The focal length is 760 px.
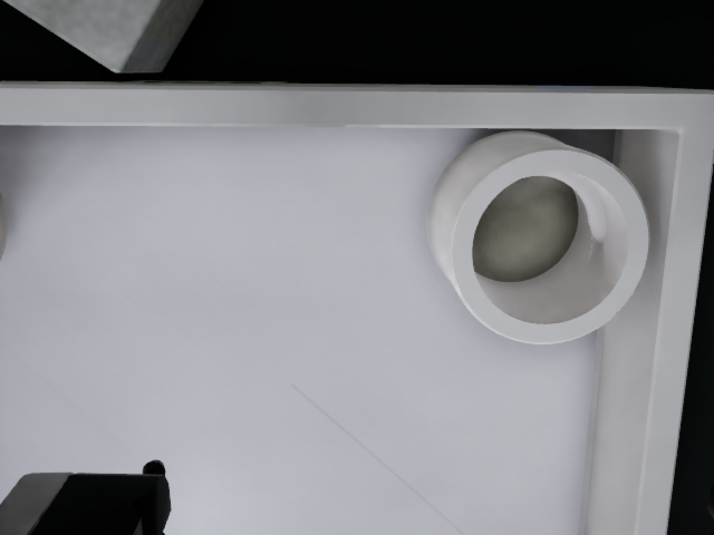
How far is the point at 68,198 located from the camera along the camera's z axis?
0.141 meters

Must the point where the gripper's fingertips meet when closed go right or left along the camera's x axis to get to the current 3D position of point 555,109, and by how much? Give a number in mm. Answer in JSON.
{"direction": "right", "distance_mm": 21}

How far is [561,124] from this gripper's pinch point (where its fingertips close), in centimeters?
6.3

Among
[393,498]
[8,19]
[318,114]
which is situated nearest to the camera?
[318,114]

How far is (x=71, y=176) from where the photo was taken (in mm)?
140

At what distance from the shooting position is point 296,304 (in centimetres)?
14.8

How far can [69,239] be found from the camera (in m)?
0.143

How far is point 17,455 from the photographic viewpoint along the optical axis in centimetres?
15.4

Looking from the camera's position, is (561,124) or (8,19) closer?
(561,124)

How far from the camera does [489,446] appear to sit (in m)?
0.157

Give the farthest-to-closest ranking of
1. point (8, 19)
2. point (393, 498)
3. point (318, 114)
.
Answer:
point (393, 498) → point (8, 19) → point (318, 114)

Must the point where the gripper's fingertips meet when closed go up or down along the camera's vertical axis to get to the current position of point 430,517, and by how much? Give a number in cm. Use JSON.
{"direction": "down", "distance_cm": 2.4}

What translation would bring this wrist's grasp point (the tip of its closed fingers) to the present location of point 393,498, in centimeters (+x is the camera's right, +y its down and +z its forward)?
(-0.2, 1.9, 7.3)

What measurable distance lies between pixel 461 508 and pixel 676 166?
84mm

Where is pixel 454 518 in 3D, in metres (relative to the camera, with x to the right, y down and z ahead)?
(0.021, 0.053, 0.161)

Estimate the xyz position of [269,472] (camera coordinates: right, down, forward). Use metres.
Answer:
(-0.018, 0.042, 0.157)

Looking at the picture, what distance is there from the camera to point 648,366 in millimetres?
129

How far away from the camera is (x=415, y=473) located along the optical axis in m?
0.158

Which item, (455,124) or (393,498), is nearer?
(455,124)

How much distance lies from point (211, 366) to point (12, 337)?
0.039 metres

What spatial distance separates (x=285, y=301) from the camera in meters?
0.148

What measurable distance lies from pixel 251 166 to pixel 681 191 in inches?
2.92

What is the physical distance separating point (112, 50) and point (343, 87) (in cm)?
3.5

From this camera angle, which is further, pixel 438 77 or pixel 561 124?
pixel 438 77

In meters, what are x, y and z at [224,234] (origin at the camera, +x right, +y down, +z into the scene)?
(-0.025, -0.006, 0.144)

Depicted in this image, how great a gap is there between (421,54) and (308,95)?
3.8 cm
